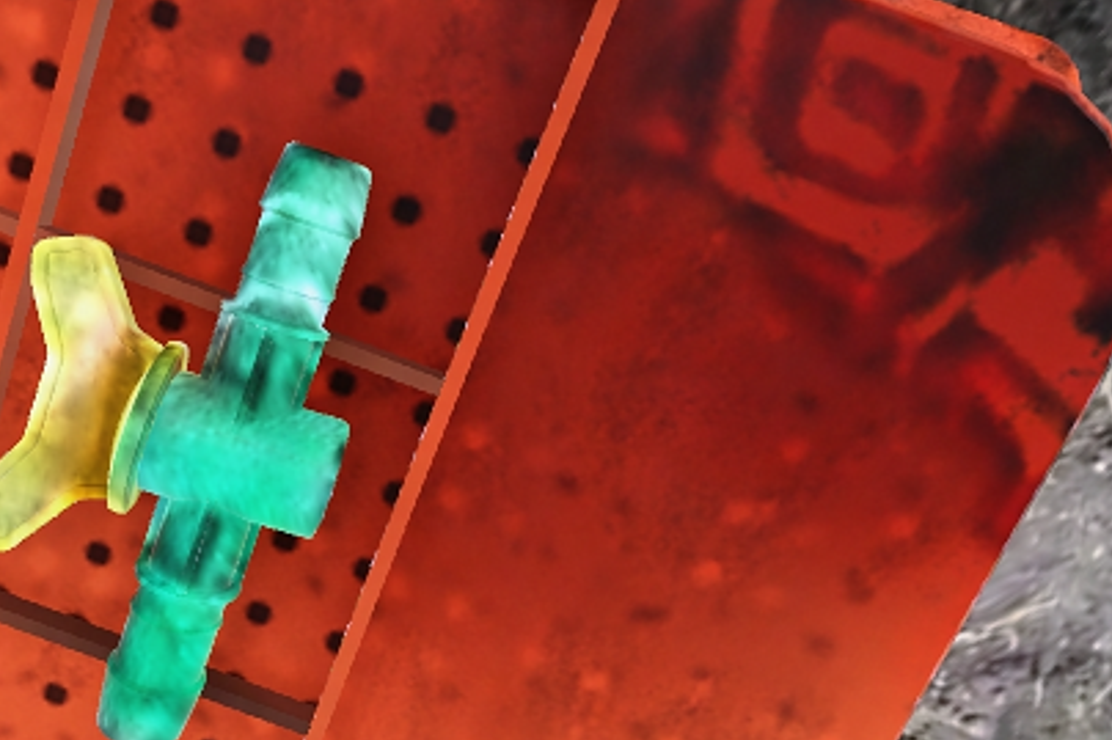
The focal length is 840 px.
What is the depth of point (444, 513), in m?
0.151
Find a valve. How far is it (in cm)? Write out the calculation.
Pixel: (89, 414)
Endpoints: (38, 393), (335, 481)
Apparent size = √((335 - 38)² + (481 - 393)²) = 310 px
Real size ≈ 4.8 cm
Depth = focal length × real size / apparent size = 840 × 4.8 / 310 = 13.0 cm
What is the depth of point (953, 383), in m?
0.142
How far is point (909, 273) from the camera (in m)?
0.139
